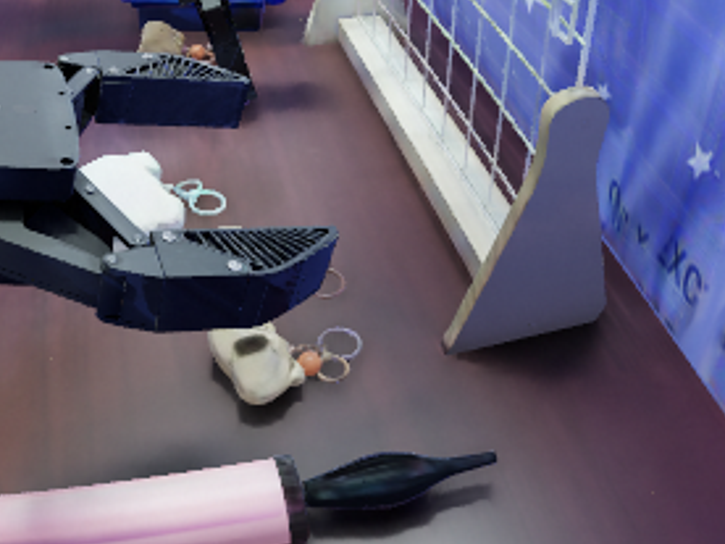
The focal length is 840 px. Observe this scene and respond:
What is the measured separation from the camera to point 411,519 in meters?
0.474

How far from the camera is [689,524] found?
470 mm

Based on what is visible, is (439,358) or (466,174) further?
(466,174)

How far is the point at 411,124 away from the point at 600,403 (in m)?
0.302

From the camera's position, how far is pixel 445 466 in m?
0.465

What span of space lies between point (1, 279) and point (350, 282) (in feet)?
1.165

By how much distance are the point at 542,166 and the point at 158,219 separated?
0.293 metres

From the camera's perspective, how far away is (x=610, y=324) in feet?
1.943

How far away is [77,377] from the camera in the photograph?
536mm

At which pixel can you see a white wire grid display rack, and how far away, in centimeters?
[521,256], 51.9 centimeters

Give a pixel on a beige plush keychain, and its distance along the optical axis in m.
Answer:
(271, 358), 0.517 m

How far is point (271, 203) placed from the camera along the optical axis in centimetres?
68.0

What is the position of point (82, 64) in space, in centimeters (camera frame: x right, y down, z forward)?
(-12.4, -9.0, 34.6)

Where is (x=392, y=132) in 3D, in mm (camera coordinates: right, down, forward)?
(27, -125, 745)

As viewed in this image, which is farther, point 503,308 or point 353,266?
point 353,266

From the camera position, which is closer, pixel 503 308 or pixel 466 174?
pixel 503 308

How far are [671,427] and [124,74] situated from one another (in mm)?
402

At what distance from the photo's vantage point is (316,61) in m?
0.856

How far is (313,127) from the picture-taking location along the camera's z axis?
0.764 m
